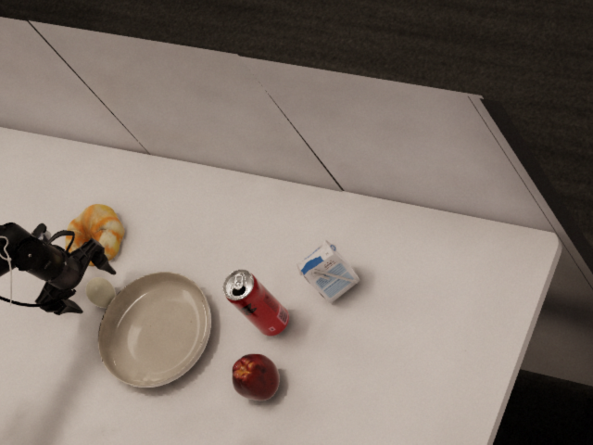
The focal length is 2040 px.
What depth would a depth sensor at the camera report for the egg at pixel (x=98, y=296), in cm? Answer in JSON. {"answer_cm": 348}
depth of the beige plate at pixel (x=154, y=333)
Answer in cm. Answer in JSON. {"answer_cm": 344}
how far away is the spot at (x=452, y=335) from the camera in this shot
Answer in cm. Answer in JSON. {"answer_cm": 322}
ok so the red soda can at pixel (x=264, y=317) and the spot at (x=544, y=434), which one is further away from the camera in this shot
Answer in JSON. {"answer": "spot at (x=544, y=434)"}
Looking at this photo, what's the depth of the spot at (x=312, y=413), in cm? Answer in JSON. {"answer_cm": 325}
distance camera the dark red fruit at pixel (x=261, y=376)
Answer in cm. Answer in JSON. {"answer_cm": 325}
